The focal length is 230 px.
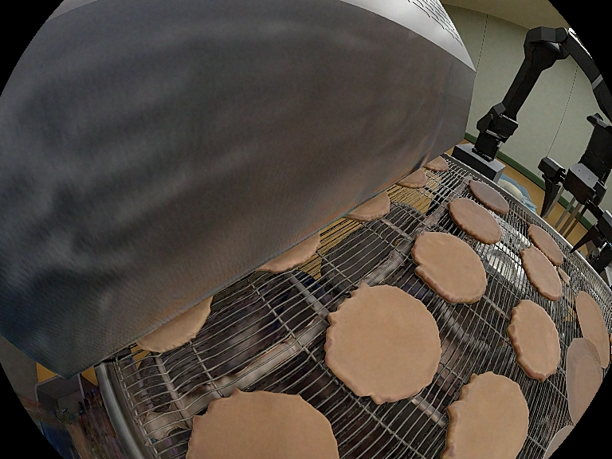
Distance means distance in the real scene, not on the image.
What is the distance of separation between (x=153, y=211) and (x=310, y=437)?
142 mm

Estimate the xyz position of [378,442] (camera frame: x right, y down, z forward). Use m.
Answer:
(0.148, 0.436, 0.310)

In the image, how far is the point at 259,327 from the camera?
1.444 feet

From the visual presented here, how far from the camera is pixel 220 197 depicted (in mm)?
106

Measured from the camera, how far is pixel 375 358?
13.0 cm

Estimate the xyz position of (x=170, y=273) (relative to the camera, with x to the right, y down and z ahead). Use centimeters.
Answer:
(-7.3, 2.4, 10.9)

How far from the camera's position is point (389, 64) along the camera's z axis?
0.13 metres

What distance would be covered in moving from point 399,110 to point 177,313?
0.23 meters

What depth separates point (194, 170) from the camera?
0.289 feet

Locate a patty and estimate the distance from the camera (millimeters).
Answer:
[537,239], 234 millimeters

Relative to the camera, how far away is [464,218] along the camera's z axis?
0.25 metres

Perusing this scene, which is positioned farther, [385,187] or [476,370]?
[476,370]

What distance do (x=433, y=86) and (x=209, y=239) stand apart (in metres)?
0.26

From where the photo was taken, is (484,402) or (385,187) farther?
(385,187)

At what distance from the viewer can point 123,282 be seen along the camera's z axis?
0.09 m

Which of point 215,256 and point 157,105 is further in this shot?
point 215,256

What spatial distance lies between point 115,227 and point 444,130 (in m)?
0.37

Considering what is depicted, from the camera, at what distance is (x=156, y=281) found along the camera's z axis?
104 millimetres
